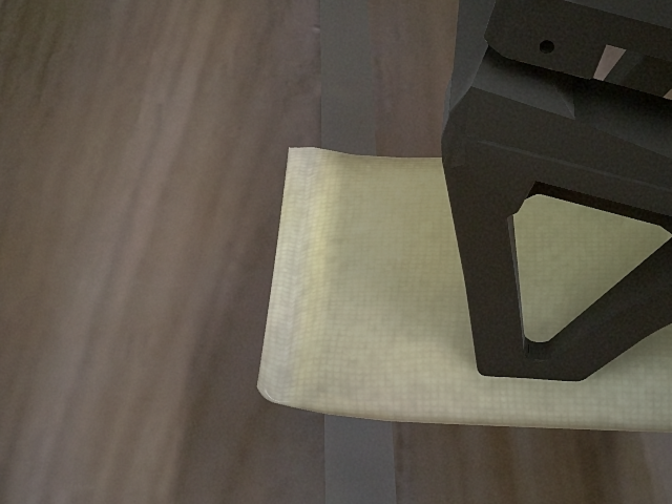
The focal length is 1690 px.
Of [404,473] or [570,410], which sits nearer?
[570,410]

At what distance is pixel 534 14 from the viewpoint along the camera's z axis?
0.27 meters

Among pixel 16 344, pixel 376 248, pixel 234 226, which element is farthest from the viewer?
pixel 234 226

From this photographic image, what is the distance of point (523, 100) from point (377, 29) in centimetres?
35.3

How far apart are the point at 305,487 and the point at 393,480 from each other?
0.02 meters

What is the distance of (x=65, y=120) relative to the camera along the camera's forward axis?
586mm

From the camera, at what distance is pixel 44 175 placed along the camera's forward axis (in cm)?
55.8

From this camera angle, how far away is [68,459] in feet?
1.47

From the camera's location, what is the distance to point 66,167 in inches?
22.12

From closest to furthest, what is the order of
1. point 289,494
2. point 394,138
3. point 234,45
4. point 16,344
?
point 289,494
point 16,344
point 394,138
point 234,45

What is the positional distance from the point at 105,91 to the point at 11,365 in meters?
0.15

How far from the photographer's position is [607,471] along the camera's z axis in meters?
0.43

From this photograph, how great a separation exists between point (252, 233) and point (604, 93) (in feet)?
0.80

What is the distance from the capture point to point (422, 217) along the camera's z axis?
37.3 cm

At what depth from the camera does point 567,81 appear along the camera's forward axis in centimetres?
29.1

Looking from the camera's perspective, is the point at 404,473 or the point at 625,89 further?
the point at 404,473

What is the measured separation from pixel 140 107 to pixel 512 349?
285 millimetres

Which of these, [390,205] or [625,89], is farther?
[390,205]

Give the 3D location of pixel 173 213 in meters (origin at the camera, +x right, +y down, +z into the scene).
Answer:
(-0.052, -0.012, 0.537)

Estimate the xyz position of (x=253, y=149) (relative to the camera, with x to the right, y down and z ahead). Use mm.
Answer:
(-28, -34, 565)

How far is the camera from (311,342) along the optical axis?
0.35 metres

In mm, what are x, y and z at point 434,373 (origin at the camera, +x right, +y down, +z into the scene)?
(20, 25, 344)

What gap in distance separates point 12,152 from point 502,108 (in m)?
0.32
